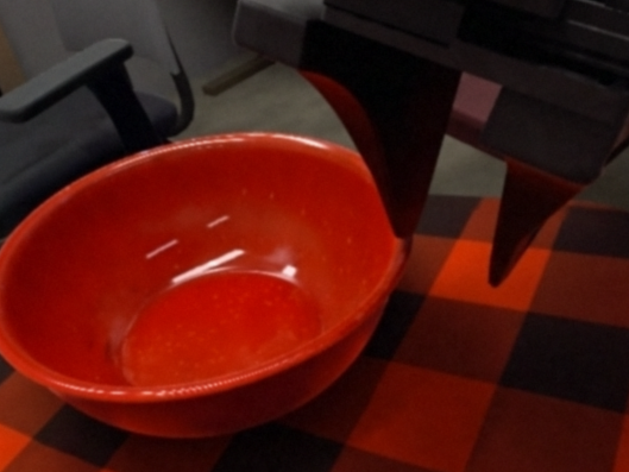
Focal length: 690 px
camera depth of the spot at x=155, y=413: 0.214m.
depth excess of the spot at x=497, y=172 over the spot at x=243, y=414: 1.518m.
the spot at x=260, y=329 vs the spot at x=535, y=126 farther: The spot at x=260, y=329.
